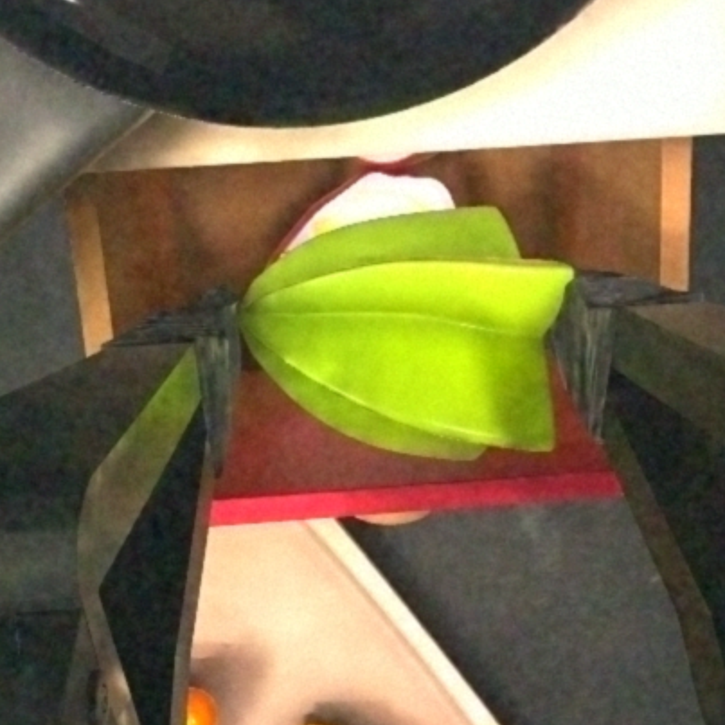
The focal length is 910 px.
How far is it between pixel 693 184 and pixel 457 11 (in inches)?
6.99

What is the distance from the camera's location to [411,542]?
11.27 inches

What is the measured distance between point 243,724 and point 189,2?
0.252m

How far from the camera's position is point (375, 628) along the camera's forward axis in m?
0.291

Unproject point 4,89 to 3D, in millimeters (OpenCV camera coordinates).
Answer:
(-46, -35, 116)

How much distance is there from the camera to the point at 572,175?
0.725 feet

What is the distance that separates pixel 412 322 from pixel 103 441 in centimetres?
6.5

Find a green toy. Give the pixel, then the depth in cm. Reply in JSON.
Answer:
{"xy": [398, 348], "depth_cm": 13.8}

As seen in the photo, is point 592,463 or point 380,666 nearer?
point 592,463

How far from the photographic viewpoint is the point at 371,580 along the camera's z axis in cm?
27.4

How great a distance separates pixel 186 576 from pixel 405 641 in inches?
7.35

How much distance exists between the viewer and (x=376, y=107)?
110 mm

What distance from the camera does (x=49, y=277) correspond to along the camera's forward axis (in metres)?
0.259

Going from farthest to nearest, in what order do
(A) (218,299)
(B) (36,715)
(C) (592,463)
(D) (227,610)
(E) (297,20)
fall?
1. (D) (227,610)
2. (C) (592,463)
3. (A) (218,299)
4. (E) (297,20)
5. (B) (36,715)

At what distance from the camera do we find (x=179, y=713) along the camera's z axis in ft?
0.358

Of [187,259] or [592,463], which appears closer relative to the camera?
[592,463]

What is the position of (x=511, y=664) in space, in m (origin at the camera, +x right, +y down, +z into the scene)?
(0.048, 0.098, 0.299)

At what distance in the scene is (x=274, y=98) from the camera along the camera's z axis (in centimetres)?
10.7
